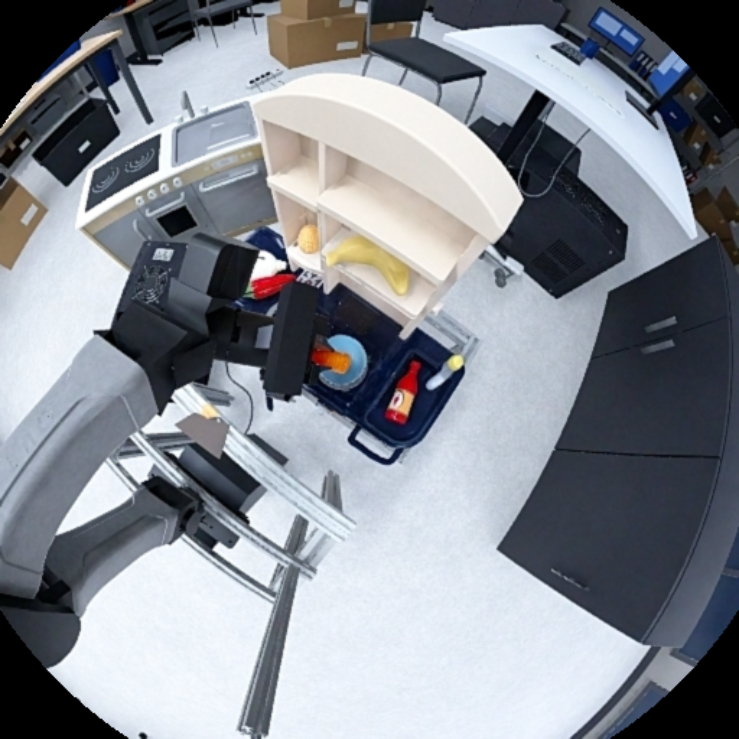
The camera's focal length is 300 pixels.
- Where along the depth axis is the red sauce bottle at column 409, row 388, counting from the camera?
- about 18.1 inches
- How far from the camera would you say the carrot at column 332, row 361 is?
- about 16.0 inches
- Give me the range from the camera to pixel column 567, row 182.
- about 29.2 inches
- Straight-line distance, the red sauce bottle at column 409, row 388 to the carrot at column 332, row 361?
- about 5.1 inches
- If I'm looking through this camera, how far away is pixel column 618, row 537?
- about 19.3 inches
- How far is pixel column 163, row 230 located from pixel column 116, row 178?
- about 10.3 inches
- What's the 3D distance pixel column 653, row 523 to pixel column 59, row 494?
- about 37.2 inches
